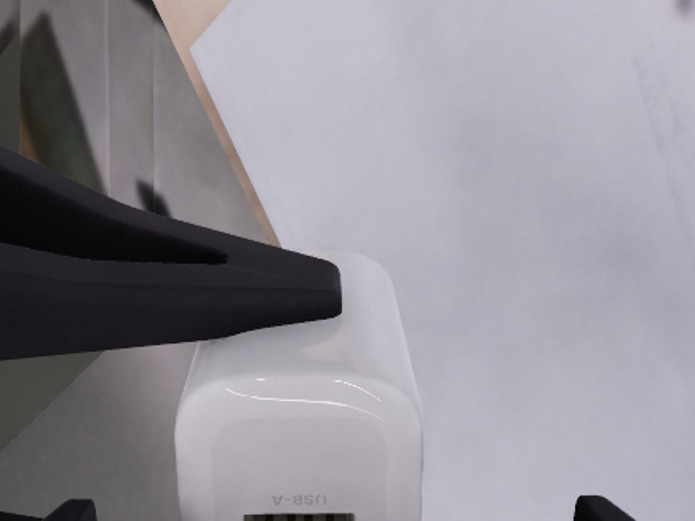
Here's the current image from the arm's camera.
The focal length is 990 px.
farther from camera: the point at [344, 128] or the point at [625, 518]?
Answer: the point at [344, 128]
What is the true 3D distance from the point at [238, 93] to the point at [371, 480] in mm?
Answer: 260 millimeters
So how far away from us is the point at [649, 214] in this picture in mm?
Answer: 254 millimeters
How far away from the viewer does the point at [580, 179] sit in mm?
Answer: 267 millimeters
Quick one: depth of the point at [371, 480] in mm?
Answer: 109 millimeters
